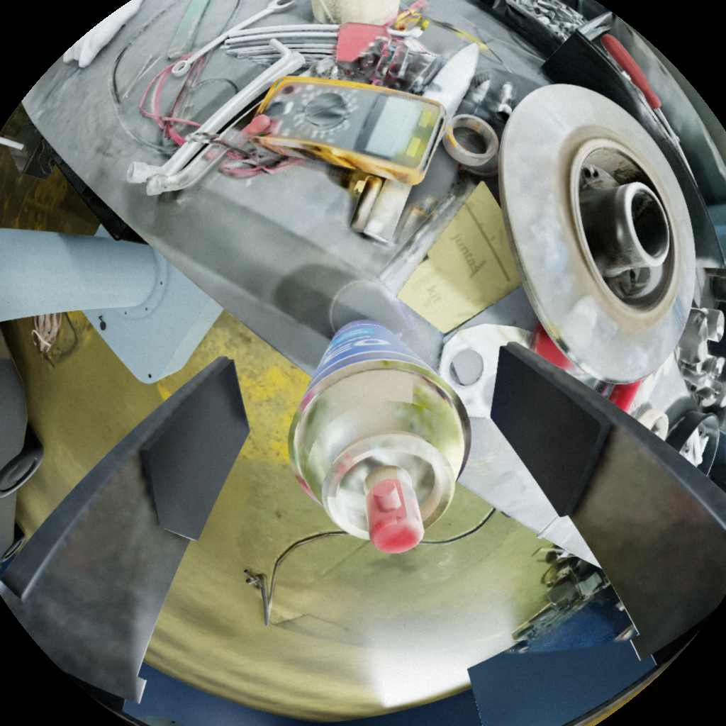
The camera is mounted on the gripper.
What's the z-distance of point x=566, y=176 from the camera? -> Measured from the camera, point x=566, y=176 is 14.3 cm away.
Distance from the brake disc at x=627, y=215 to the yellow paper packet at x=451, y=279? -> The distance from the yellow paper packet at x=451, y=279 to the brake disc at x=627, y=215 is 15.2 cm.
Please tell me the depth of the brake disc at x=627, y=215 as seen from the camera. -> The range from the camera to the brake disc at x=627, y=215 is 13.1 cm.
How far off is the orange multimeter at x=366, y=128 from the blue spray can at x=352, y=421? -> The blue spray can at x=352, y=421 and the orange multimeter at x=366, y=128 sit about 20.0 cm from each other.
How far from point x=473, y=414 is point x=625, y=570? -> Straight-line distance, point x=625, y=570 to point x=473, y=414: 21.8 cm.
